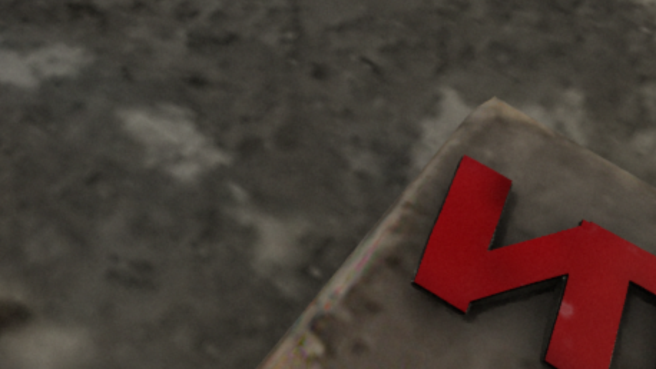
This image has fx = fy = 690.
The distance between the lens and pixel [514, 239] is 164 millimeters.
distance from pixel [605, 20] to pixel [85, 97] is roughly 192 millimeters
Along the camera's viewing axis, pixel [593, 175] is 176 millimeters out.
Between pixel [530, 249] and pixel [605, 20], the one more in the foreground is pixel [530, 249].
Going straight from pixel [487, 6] to pixel [530, 249] covers 139 millimeters.
Checking pixel [487, 6] against pixel [85, 97], the one with less depth is pixel [85, 97].
Pixel [593, 175] lies at a distance from pixel [133, 27] of about 159 millimeters.
